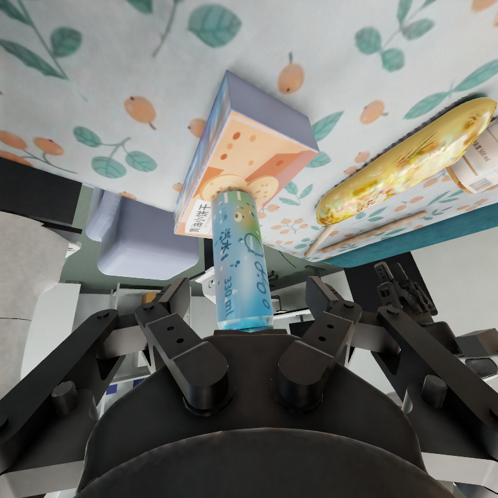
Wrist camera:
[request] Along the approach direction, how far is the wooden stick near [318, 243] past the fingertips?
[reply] Approx. 340 mm.
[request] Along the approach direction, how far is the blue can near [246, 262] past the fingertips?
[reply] Approx. 36 mm.
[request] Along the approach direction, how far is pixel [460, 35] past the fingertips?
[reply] Approx. 53 mm.
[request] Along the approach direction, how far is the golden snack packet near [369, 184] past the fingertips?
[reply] Approx. 142 mm.
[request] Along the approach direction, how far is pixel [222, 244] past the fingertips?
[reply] Approx. 51 mm.
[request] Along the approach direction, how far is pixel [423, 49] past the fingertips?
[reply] Approx. 58 mm.
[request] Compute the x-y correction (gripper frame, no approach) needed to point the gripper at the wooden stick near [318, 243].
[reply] Right by 178 mm / down by 49 mm.
